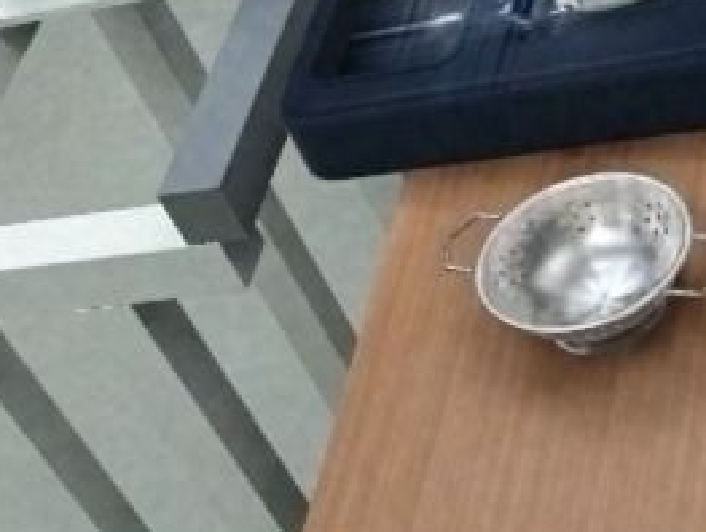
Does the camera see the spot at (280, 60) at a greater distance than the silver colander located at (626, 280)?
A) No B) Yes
B
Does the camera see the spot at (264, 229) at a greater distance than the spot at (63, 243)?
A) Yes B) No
A
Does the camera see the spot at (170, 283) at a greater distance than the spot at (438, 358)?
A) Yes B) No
A
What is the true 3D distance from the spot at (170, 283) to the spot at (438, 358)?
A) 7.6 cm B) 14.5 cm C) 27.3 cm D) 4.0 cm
C
